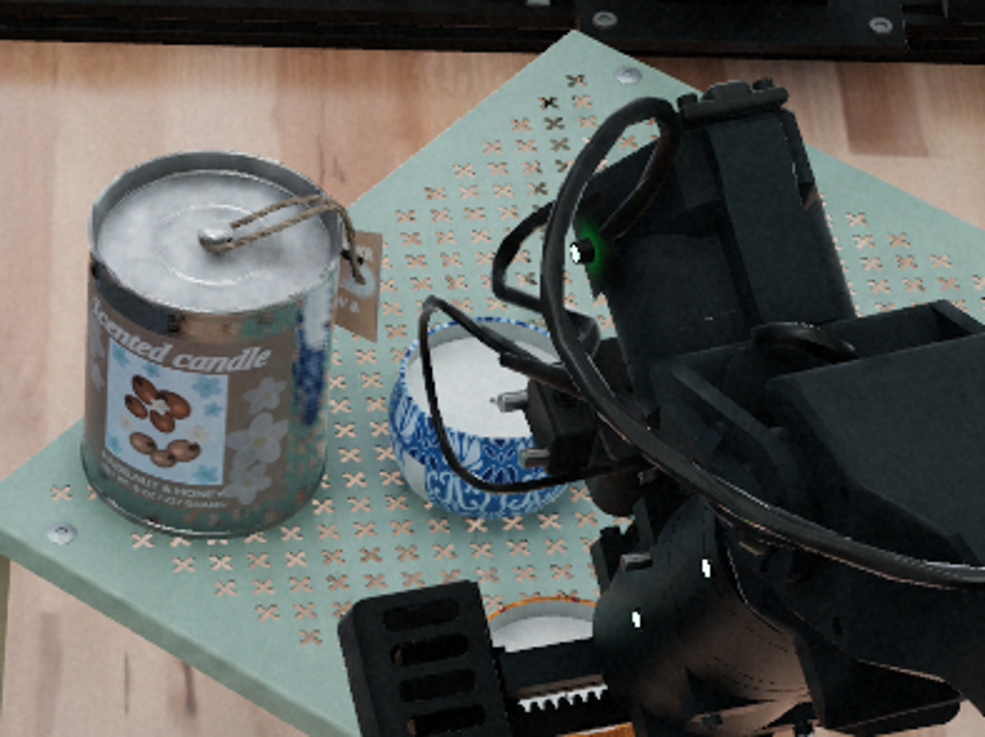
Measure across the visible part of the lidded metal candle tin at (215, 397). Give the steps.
True size ≈ 7.3 cm
Edge pixels: (85, 392), (327, 402)
Size in the image = √((327 - 85)² + (402 - 392)²) = 242 px
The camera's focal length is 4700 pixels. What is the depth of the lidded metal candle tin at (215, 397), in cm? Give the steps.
Depth = focal length · true size / size in the image = 4700 · 7.3 / 242 = 141.8 cm
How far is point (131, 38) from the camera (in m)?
1.85
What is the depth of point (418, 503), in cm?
143.6
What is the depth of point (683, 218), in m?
1.12
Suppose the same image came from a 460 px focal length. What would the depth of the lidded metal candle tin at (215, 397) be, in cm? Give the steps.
Depth = focal length · true size / size in the image = 460 · 7.3 / 242 = 13.9 cm
